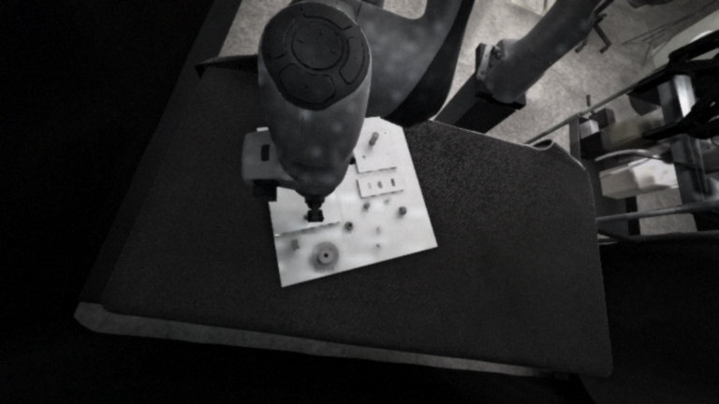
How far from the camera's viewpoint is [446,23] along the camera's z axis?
0.634 feet

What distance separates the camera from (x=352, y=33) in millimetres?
147

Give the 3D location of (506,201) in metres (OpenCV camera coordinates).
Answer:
(0.431, -0.001, 0.655)

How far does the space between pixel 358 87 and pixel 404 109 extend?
9.8cm

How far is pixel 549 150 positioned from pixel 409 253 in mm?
597

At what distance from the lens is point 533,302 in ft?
1.941

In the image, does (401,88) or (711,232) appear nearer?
(401,88)

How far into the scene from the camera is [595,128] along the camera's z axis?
122.1 cm

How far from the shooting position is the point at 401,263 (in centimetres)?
55.0

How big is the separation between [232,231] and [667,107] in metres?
1.625

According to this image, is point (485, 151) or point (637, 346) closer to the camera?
point (485, 151)

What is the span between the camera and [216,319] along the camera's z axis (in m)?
0.446

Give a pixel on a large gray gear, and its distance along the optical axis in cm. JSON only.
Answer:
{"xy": [323, 246], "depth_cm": 50.7}

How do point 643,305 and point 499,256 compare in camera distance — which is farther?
point 643,305

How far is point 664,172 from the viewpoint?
986 mm

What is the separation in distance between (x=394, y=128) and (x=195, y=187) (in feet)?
1.688

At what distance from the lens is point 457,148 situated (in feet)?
2.192

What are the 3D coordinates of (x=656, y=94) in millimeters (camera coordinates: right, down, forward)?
(1409, -508, 1063)
